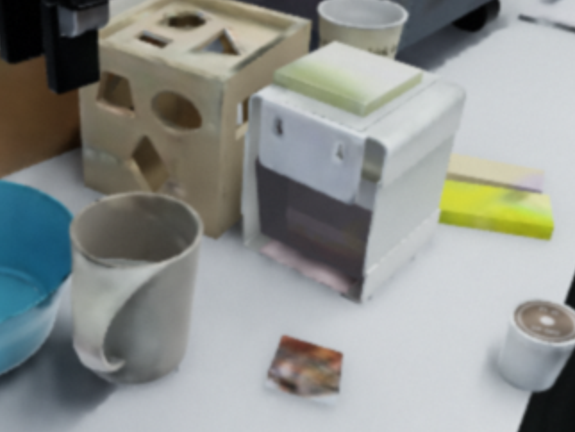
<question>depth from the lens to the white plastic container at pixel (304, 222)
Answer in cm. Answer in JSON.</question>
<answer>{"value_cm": 64.5}</answer>
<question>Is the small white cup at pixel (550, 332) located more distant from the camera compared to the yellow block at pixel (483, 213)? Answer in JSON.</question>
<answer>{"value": false}</answer>
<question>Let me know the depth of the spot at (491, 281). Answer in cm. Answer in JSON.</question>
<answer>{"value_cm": 66.9}</answer>
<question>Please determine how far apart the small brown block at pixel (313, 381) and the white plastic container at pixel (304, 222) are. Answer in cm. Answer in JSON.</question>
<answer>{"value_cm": 14.6}</answer>
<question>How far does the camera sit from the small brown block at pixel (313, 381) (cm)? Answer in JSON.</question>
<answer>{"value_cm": 53.9}</answer>
